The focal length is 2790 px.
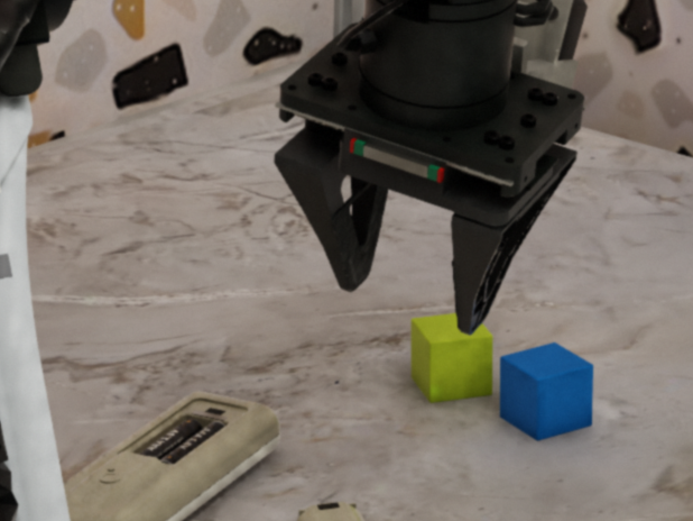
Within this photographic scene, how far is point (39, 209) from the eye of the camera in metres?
1.47

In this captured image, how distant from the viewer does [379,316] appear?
1.33 m

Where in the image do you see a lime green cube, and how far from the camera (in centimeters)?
(453,353), 123.4 centimeters

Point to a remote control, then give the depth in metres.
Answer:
[145, 495], 1.108 metres

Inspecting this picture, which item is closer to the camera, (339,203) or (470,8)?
(470,8)

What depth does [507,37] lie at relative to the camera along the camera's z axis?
1.03m

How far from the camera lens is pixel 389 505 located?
1.15 meters

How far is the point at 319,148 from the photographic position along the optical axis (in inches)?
42.36

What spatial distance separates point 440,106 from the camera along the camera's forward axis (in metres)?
1.03

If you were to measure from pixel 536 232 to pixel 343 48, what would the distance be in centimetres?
42.4

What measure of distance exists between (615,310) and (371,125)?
1.063 ft

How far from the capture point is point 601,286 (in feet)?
4.47

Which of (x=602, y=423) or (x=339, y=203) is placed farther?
(x=602, y=423)

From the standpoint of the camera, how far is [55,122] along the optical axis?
161.1 centimetres

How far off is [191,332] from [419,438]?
0.16m

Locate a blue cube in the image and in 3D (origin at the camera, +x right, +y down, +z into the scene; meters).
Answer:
[539,403], at (0.083, 0.061, 1.196)

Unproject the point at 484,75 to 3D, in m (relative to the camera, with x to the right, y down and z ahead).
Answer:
(0.051, -0.068, 1.034)

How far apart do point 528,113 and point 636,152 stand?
1.650ft

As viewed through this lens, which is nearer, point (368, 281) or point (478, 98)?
point (478, 98)

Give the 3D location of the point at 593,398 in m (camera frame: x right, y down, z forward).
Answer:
(0.110, 0.061, 1.243)
